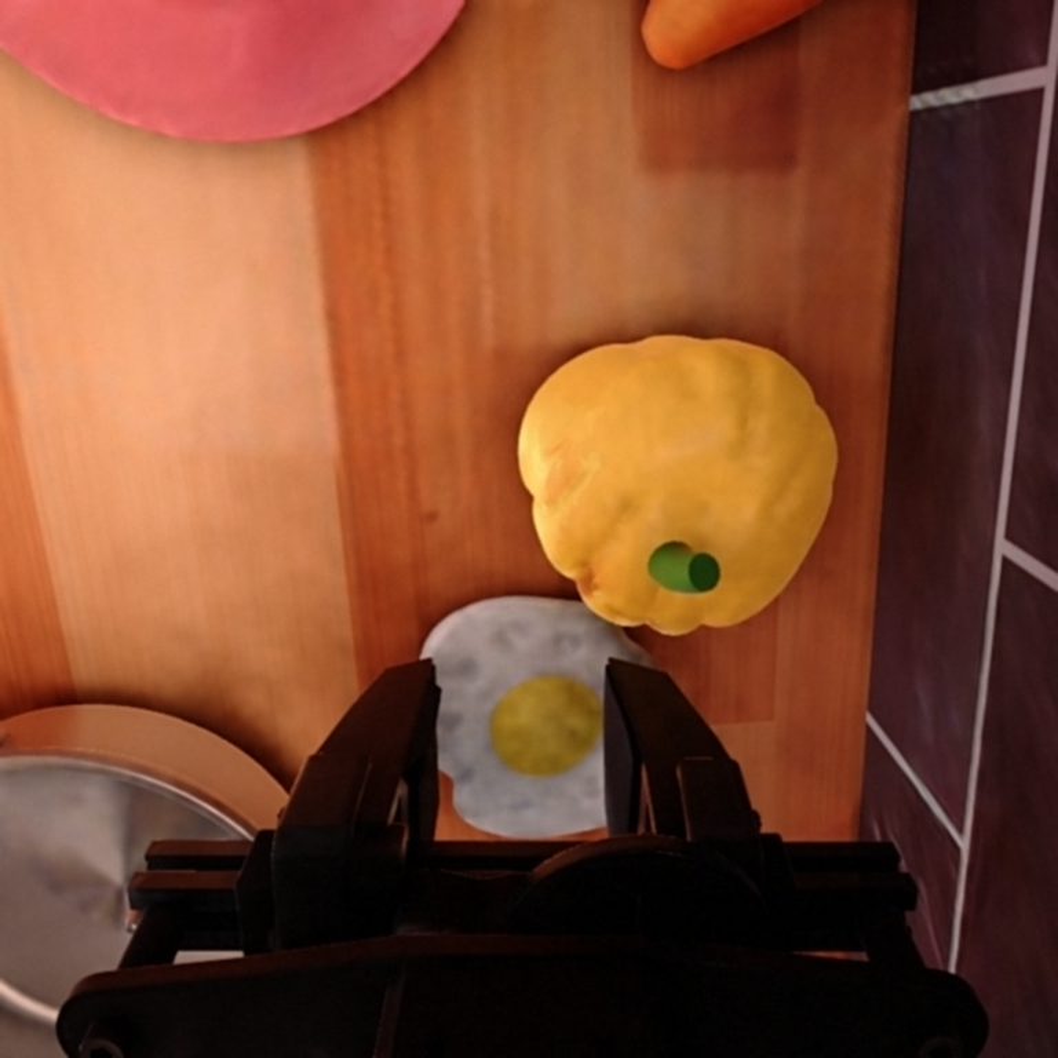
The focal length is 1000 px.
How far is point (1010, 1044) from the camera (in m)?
0.163
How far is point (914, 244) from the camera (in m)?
0.181
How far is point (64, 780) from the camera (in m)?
0.210
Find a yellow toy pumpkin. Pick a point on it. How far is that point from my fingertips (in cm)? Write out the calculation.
Where the fingertips would meet: pixel (522, 731), depth ≈ 16.9 cm
Yellow toy pumpkin: pixel (689, 433), depth ≈ 15.3 cm
Forward = object depth − fingertip depth = 15.3 − 16.9 = -1.6 cm
Right of the fingertips ≈ 2.6 cm
Down from the fingertips ≈ -4.9 cm
Straight-line distance = √(forward² + right² + down²) = √((-1.6)² + 2.6² + (-4.9)²) = 5.8 cm
